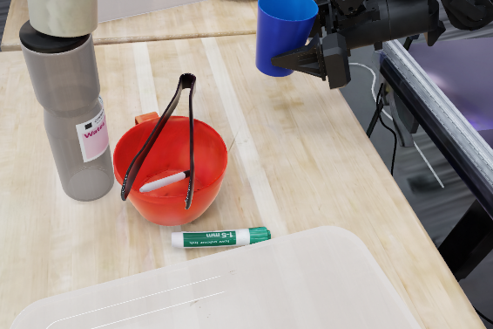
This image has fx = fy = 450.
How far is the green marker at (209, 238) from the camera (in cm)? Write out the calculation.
Physical span ~ 9.4 cm
Opposite edges: (171, 240), (249, 237)
Apparent span = sqrt((249 - 171)**2 + (240 - 237)**2) = 78 px
Distance = focal length * physical span / apparent span = 450 * 9.4 / 78 = 54.2 cm
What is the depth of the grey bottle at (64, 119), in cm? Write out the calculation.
Physical span ~ 6.9 cm
Opposite edges: (43, 123), (104, 113)
Apparent span = sqrt((104 - 43)**2 + (123 - 113)**2) = 62 px
Distance = focal length * physical span / apparent span = 450 * 6.9 / 62 = 50.1 cm
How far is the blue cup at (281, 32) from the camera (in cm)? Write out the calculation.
Physical span ~ 7.2 cm
Opposite edges: (256, 32), (309, 34)
Apparent span = sqrt((309 - 256)**2 + (34 - 32)**2) = 53 px
Distance = focal length * physical span / apparent span = 450 * 7.2 / 53 = 61.1 cm
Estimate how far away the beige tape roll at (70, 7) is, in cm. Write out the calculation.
Physical span ~ 6.3 cm
Opposite edges: (27, 4), (97, 2)
Apparent span = sqrt((97 - 27)**2 + (4 - 2)**2) = 70 px
Distance = focal length * physical span / apparent span = 450 * 6.3 / 70 = 40.5 cm
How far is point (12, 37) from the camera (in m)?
0.849
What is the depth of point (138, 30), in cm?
87.6
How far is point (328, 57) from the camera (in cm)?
56.0
